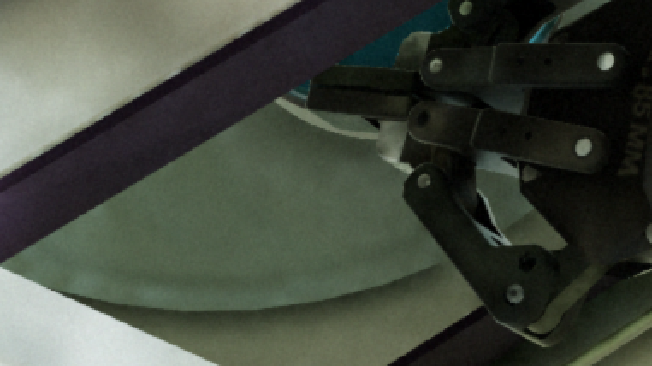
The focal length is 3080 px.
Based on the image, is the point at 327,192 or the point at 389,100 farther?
the point at 327,192

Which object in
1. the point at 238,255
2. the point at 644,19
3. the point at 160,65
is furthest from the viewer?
the point at 238,255

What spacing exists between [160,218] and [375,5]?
0.236 metres

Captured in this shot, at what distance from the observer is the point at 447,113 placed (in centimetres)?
87.9

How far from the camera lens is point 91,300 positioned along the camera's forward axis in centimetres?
95.7

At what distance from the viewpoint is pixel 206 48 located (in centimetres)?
71.7

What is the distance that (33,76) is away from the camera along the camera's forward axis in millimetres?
714

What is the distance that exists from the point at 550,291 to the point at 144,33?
0.592ft

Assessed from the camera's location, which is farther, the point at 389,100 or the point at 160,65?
the point at 389,100

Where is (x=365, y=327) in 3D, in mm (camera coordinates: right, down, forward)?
(12, 45, 952)

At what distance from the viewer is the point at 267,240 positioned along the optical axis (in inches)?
37.79

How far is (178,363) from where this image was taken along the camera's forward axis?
2.228ft

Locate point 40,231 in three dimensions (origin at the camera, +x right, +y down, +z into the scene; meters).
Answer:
(-0.068, 0.012, 0.729)

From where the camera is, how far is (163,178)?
0.970 m

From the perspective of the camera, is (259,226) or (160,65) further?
(259,226)

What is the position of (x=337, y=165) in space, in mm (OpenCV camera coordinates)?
(4, -6, 972)

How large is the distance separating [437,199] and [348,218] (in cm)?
9.5

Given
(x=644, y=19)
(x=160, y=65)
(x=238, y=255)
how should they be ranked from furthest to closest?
(x=238, y=255)
(x=644, y=19)
(x=160, y=65)

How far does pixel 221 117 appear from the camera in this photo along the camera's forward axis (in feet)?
2.426

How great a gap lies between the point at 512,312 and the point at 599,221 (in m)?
0.034

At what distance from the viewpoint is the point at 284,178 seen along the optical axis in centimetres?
97.0

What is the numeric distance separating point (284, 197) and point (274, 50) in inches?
9.47
